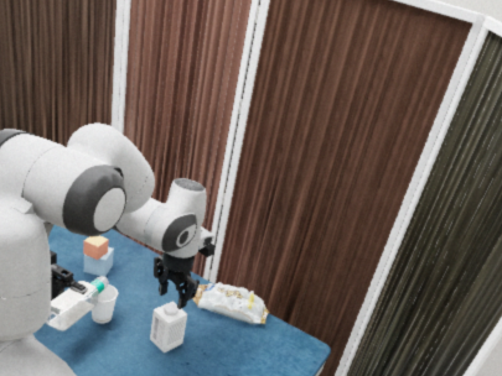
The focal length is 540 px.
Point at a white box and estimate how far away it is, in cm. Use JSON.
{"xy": [169, 335], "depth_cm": 141.1}
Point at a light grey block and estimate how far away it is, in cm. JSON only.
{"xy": [98, 269], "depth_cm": 161.1}
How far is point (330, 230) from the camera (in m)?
1.816
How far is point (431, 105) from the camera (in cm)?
156.0
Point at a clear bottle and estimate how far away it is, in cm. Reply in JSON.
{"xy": [74, 304], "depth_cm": 127.5}
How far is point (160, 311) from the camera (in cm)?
140.7
